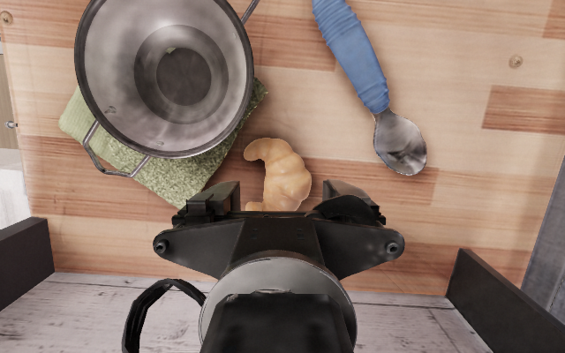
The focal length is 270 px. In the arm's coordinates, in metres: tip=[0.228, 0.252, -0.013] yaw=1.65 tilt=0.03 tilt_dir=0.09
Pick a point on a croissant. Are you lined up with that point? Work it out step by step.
Croissant: pixel (288, 182)
Where the gripper would land: (279, 192)
Offset right in the image ≈ 0.006 m
Offset up in the image ≈ 0.008 m
Image right, in the arm's axes = (cos(yaw), sin(yaw)) = (cos(1.65), sin(1.65)) = (-0.079, 0.997)
Image up, in the arm's axes = (-sin(yaw), cos(yaw)) = (-0.997, -0.079)
Move = offset right × image right + offset up × image up = 0.006 × (-0.079, 0.997) + 0.008 × (-0.997, -0.079) = (-0.008, 0.005) m
New position = tip + move = (0.228, 0.252) + (-0.008, 0.005) = (0.220, 0.257) m
Distance to move = √((-0.008)² + 0.005²) = 0.009 m
Lined up (within 0.02 m)? 0.009 < 0.02, so yes
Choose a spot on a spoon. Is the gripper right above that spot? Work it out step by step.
Spoon: pixel (346, 30)
Where the gripper would land: (279, 192)
Offset right in the image ≈ 0.040 m
Offset up in the image ≈ 0.100 m
Image right, in the arm's axes = (cos(yaw), sin(yaw)) = (cos(1.65), sin(1.65)) = (-0.079, 0.997)
Image up, in the arm's axes = (-sin(yaw), cos(yaw)) = (-0.997, -0.079)
Move = offset right × image right + offset up × image up = 0.040 × (-0.079, 0.997) + 0.100 × (-0.997, -0.079) = (-0.103, 0.032) m
New position = tip + move = (0.228, 0.252) + (-0.103, 0.032) = (0.125, 0.284) m
Distance to move = √((-0.103)² + 0.032²) = 0.108 m
Lined up (within 0.02 m)? 0.108 ≥ 0.02, so no
